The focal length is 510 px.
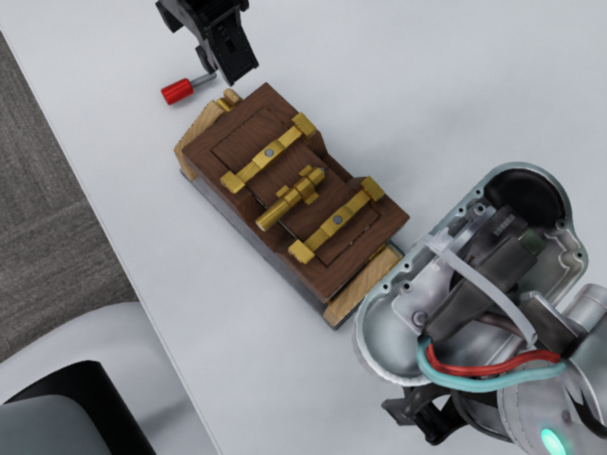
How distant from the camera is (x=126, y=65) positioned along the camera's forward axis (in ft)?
1.653

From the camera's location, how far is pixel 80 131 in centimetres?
48.0

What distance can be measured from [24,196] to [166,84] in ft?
3.022

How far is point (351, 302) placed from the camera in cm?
38.0

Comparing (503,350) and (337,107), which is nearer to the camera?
(503,350)

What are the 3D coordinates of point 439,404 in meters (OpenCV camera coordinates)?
(0.111, 0.146, 0.421)

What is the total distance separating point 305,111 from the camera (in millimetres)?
497

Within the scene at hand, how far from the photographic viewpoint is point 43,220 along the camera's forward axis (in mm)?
1224

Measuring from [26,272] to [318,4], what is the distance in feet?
3.227

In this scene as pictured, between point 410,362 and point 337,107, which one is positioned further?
point 337,107

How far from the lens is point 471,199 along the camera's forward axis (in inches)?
7.28

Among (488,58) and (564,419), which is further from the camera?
(488,58)

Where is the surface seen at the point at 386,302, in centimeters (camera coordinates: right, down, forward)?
(2.9, 2.6, 18.0)

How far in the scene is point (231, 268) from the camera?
447 millimetres

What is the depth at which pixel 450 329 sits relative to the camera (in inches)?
6.61

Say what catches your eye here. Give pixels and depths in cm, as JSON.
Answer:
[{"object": "hinge pin", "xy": [283, 204], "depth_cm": 37.2}, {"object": "brown rectangular panel", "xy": [322, 212], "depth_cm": 38.3}, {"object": "lock pin", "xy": [172, 93], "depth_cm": 47.9}]

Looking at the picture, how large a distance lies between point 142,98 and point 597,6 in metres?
0.488

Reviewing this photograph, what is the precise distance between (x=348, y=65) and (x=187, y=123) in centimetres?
17.0
